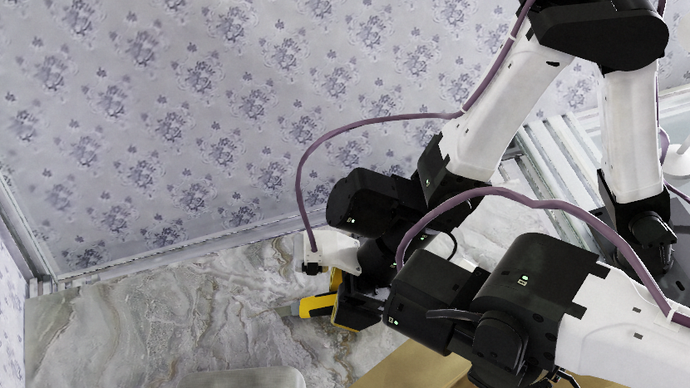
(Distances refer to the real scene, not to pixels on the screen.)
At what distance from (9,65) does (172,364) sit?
420 mm

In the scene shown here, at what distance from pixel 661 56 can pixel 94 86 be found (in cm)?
68.7

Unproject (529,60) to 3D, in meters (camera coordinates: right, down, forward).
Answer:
(0.178, -0.129, 0.928)

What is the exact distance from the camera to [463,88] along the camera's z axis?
4.482 ft

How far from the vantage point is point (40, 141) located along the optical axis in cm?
125.2

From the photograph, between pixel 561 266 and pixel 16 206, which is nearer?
pixel 561 266

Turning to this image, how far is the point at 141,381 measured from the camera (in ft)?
3.90

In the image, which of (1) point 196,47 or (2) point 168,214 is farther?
(2) point 168,214

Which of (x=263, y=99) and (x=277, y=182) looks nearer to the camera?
(x=263, y=99)

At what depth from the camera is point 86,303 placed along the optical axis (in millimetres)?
1296

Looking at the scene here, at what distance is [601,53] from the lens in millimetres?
911

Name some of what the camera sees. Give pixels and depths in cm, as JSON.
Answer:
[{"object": "grey oblong case", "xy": [273, 384], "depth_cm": 111.3}]

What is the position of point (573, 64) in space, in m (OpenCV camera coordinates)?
(0.327, -0.186, 1.384)

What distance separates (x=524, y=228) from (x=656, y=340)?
68.9 cm

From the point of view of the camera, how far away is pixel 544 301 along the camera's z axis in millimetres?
625

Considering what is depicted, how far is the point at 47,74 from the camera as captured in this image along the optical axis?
119.1 cm

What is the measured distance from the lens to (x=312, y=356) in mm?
1180

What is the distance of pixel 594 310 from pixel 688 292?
1.918 feet
